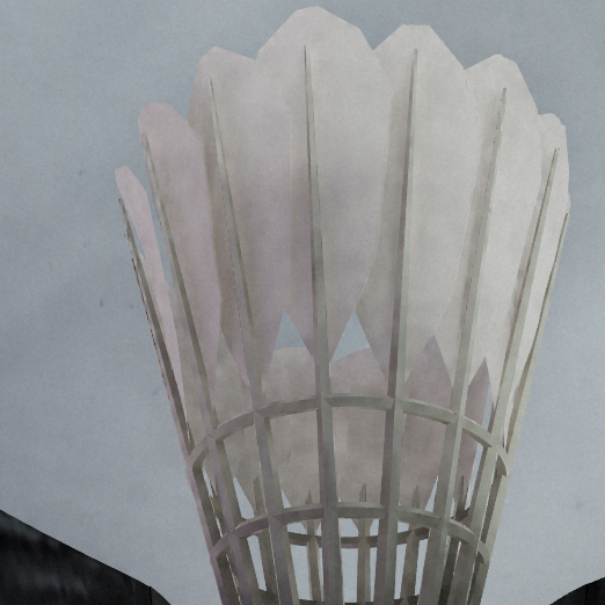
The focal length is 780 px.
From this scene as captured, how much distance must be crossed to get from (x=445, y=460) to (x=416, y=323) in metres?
0.014

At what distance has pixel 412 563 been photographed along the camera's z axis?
0.094m

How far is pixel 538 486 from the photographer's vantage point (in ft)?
0.607

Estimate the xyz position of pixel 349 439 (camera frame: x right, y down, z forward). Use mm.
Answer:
(7, 21, 117)

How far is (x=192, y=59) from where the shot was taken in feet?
0.617

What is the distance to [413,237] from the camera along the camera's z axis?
3.19 inches

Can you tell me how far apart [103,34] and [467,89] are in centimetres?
13.3

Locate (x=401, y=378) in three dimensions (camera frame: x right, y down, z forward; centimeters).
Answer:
(1.0, 0.7, 7.4)

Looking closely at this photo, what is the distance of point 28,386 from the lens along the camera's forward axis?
0.761 feet

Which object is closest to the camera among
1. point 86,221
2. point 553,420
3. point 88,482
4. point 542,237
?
point 542,237

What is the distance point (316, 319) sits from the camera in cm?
7.6

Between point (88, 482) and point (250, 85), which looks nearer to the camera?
point (250, 85)

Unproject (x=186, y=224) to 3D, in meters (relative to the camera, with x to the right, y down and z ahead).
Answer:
(-0.013, -0.009, 0.090)

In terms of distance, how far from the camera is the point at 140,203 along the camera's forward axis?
98 mm

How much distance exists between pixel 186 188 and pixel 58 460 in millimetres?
168

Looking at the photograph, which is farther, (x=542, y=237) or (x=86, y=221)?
(x=86, y=221)

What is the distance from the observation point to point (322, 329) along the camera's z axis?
7.6cm

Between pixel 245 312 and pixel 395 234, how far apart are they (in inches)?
0.69

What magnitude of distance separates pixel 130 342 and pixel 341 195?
0.477 ft

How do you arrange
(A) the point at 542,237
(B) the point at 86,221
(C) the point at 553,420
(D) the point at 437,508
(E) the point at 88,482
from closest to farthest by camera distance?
(D) the point at 437,508
(A) the point at 542,237
(C) the point at 553,420
(B) the point at 86,221
(E) the point at 88,482

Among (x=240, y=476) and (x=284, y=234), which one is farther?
(x=240, y=476)

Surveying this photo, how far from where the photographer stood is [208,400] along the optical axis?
0.081 meters

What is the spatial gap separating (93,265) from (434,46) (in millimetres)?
145
